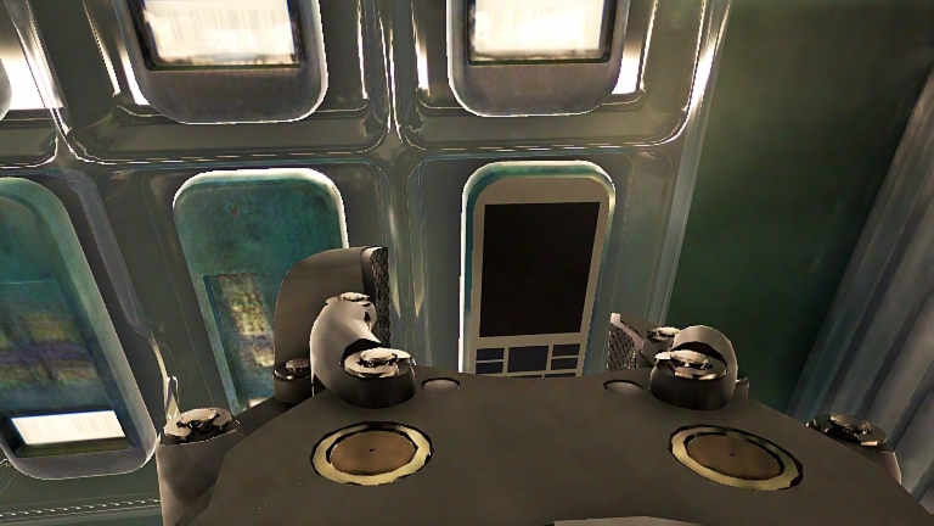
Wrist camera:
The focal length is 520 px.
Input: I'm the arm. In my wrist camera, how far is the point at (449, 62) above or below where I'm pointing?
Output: 8.1 centimetres up
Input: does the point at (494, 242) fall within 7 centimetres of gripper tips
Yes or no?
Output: yes
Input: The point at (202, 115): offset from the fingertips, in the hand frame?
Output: 8.6 centimetres left, 6.5 centimetres up and 0.6 centimetres forward
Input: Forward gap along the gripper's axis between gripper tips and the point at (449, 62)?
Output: 1.1 centimetres
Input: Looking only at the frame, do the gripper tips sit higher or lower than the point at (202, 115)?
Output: lower
